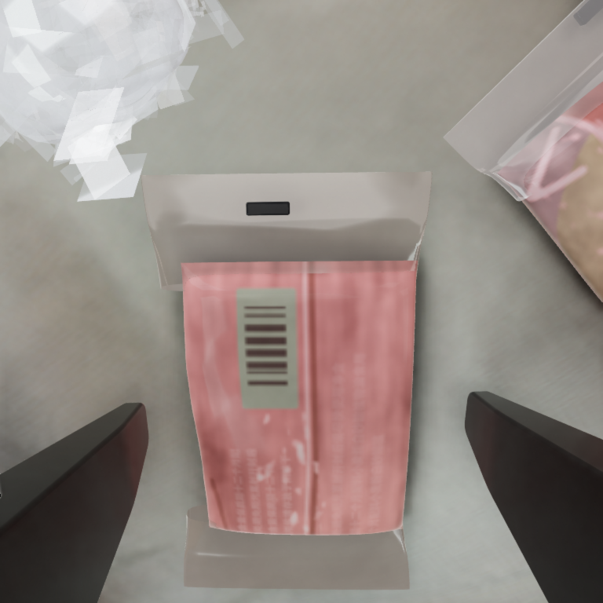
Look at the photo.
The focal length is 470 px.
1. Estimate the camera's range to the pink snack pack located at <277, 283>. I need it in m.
0.106 m
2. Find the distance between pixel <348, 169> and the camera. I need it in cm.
11.0 cm
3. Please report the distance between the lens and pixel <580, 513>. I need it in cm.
7.3 cm
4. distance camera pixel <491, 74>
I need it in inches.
4.1 in
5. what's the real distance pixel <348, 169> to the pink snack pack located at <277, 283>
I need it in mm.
32 mm
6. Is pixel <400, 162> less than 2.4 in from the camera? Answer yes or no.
no
